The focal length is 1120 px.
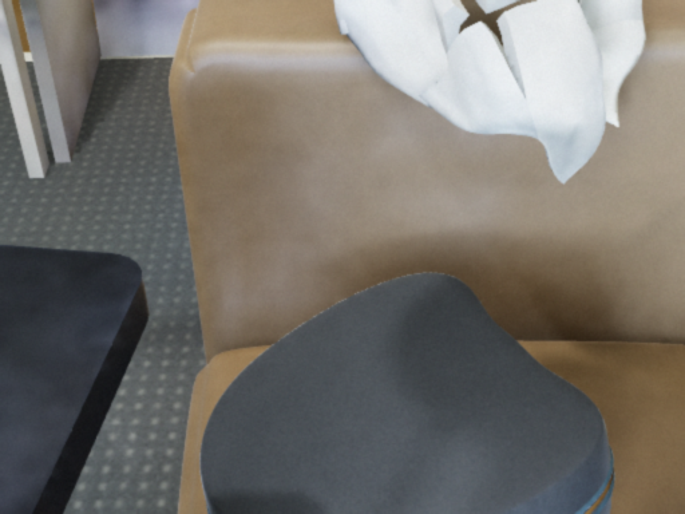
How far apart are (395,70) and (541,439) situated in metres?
0.251

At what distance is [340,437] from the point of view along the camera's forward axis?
0.658 metres

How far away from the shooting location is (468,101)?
668 mm

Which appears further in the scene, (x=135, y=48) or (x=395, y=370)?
(x=135, y=48)

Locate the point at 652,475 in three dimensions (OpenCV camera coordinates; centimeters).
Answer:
(20.4, 14.4, 74.1)

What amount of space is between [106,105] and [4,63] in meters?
0.345

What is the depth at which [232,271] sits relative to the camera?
85.7 centimetres

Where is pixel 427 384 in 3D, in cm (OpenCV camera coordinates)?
(5.1, 7.7, 67.8)

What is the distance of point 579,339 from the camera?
2.954 ft

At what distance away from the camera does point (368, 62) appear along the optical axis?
2.421ft

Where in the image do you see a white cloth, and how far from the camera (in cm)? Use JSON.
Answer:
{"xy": [570, 94], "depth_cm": 64.7}

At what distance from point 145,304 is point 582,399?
0.285 meters

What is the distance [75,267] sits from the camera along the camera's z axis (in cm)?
49.4

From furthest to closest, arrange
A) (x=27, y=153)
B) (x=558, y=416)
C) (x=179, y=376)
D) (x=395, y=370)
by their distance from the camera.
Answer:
(x=27, y=153), (x=179, y=376), (x=395, y=370), (x=558, y=416)

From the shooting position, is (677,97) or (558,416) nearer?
(558,416)

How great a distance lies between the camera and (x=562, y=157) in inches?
26.01

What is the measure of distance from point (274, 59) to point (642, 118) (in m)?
0.258

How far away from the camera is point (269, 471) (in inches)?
25.64
